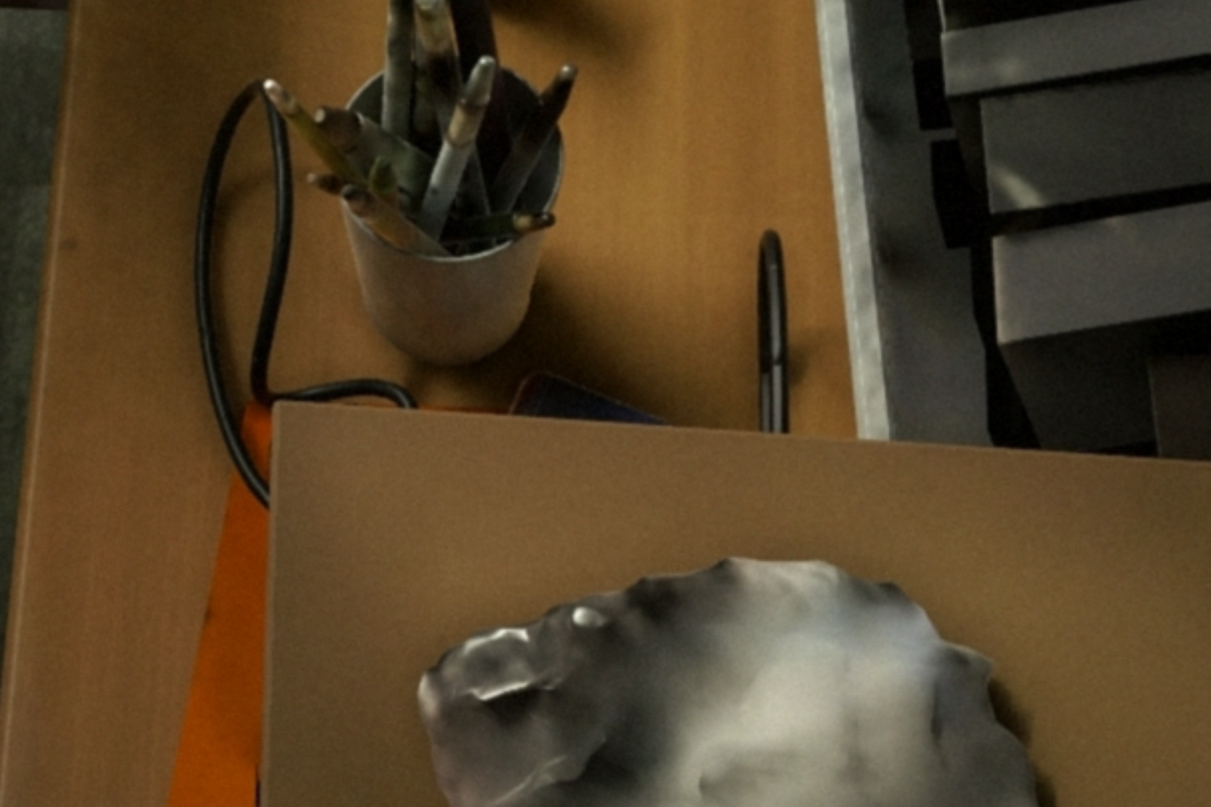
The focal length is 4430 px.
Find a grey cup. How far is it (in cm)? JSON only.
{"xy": [466, 316], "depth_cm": 142.2}
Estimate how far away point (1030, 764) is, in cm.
104.1
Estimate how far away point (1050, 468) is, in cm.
109.3
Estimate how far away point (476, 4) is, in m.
1.395
